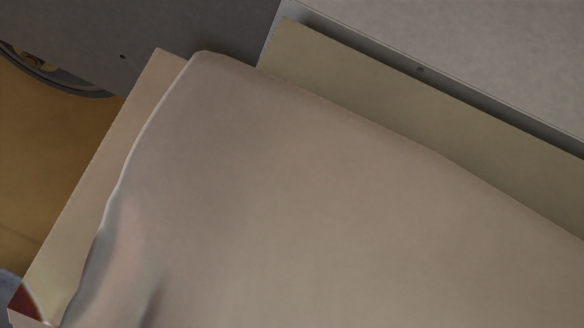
Query: Need depth of pixel (x=166, y=45) from the camera. (in cm) Roughly is fine. Digits only.
Result: 57
Query: From this vantage point, how far off is pixel (x=82, y=20) (cm)? Roughly is fine. Digits only.
Result: 59
Query: Pixel (x=54, y=162) vs pixel (x=514, y=105): is the first one nearer the camera?
Result: no
